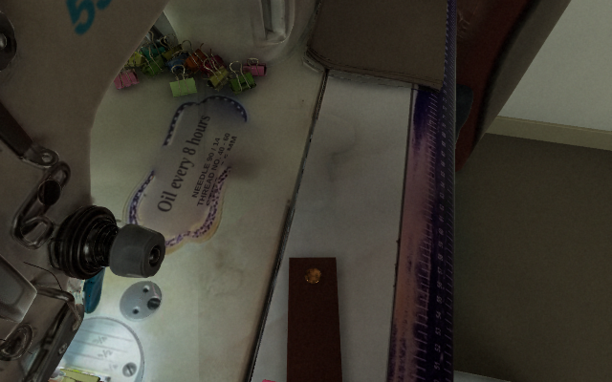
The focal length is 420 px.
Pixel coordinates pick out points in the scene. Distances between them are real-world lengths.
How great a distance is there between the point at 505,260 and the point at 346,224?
0.938m

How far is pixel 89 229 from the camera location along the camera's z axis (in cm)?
13.6

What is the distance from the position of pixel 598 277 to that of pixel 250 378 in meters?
1.113

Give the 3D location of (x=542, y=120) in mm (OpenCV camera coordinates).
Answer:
(696, -207, 1231)

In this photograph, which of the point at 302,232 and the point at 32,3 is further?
the point at 302,232

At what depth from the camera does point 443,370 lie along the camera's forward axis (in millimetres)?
248

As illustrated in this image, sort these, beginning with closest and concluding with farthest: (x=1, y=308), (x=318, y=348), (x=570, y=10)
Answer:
(x=1, y=308), (x=318, y=348), (x=570, y=10)

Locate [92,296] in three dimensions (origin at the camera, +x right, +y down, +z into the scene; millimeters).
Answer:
(-93, 46, 182)

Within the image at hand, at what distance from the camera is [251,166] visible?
306mm

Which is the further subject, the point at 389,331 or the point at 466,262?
the point at 466,262

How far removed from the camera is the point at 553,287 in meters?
1.031

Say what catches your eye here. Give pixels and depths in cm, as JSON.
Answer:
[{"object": "olive yellow binder clip", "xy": [221, 74], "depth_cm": 34.6}, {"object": "rust binder clip", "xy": [194, 66], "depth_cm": 34.9}, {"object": "green binder clip", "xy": [152, 70], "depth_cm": 35.3}, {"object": "brown leather sheet", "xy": [384, 74], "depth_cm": 35.2}, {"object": "tension knob", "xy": [127, 248], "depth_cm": 13.1}]

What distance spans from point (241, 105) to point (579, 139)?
49.63 inches

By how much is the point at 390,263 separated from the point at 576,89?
112.9 cm

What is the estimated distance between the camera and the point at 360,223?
0.282 metres

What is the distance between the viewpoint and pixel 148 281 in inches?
10.18

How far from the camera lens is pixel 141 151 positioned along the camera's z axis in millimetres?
314

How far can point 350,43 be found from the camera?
0.371m
